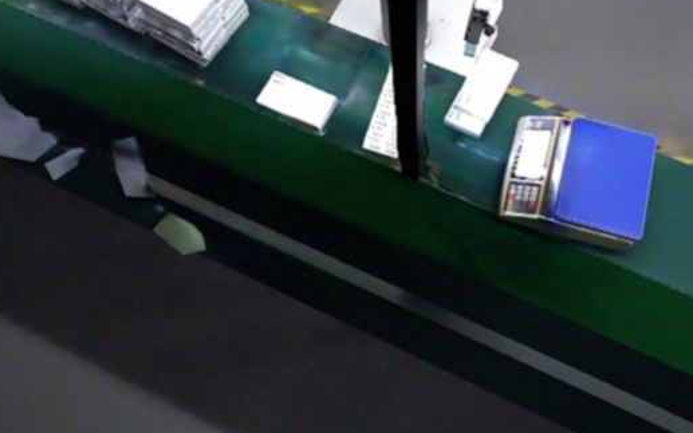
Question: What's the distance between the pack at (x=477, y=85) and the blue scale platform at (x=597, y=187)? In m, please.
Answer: Around 0.42 meters

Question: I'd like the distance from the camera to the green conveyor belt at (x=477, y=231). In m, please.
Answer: Around 1.63 meters

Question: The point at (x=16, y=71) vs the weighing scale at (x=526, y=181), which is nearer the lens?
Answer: The weighing scale at (x=526, y=181)

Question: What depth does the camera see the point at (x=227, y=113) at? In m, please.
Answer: Around 1.82 meters

